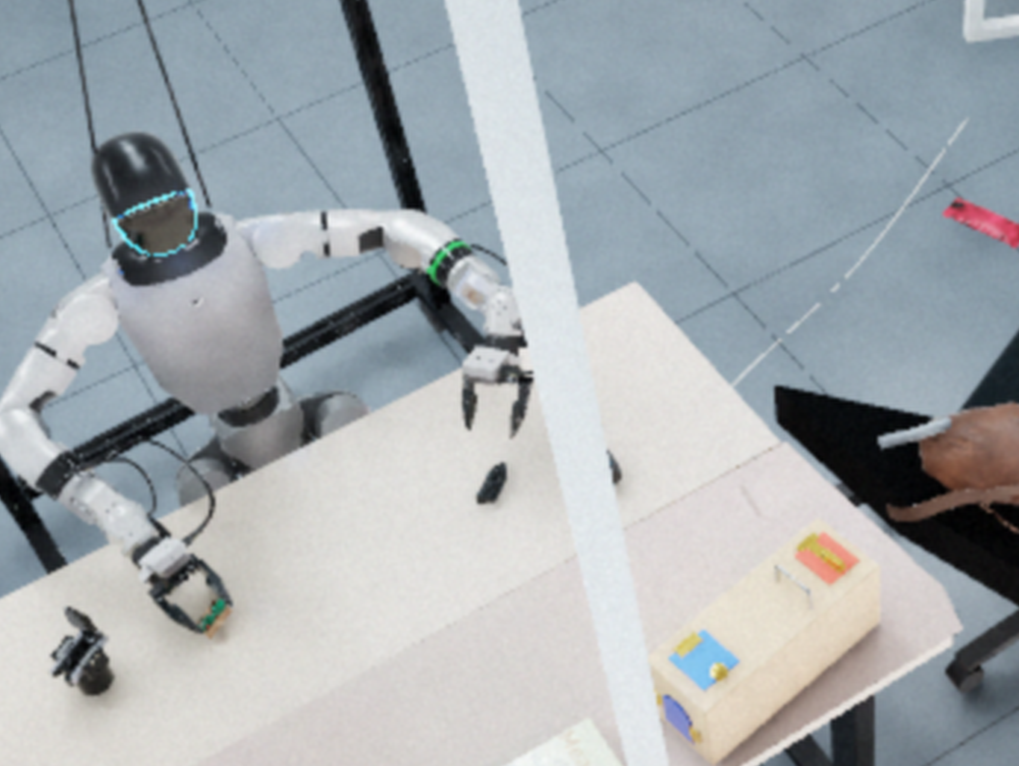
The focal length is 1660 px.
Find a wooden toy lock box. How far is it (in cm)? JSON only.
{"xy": [796, 626], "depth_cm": 207.3}
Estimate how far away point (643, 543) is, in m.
2.329
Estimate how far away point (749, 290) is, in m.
3.742
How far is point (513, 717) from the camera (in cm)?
216.8
